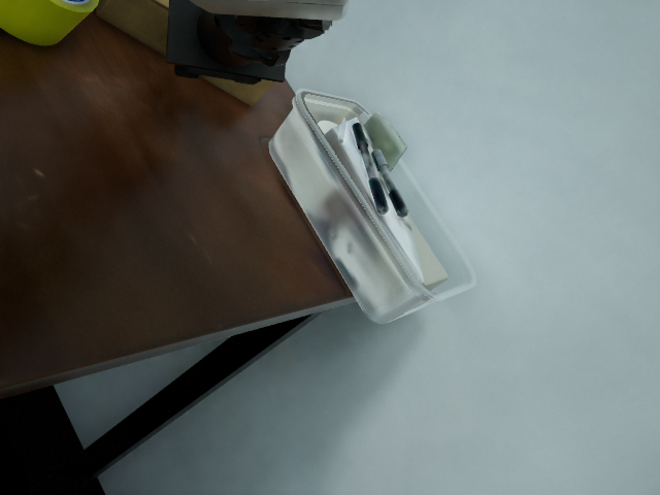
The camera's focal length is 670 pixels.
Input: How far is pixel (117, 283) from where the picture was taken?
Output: Pixel (117, 283) appears at a camera distance of 17.4 inches.
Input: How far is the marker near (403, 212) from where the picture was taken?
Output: The marker near (403, 212) appears at a camera distance of 27.2 inches.
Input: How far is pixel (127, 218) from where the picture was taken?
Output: Pixel (127, 218) appears at a camera distance of 19.2 inches.
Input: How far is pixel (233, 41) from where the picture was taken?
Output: Pixel (233, 41) appears at a camera distance of 19.5 inches.
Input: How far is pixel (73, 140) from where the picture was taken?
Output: Pixel (73, 140) appears at a camera distance of 19.4 inches.
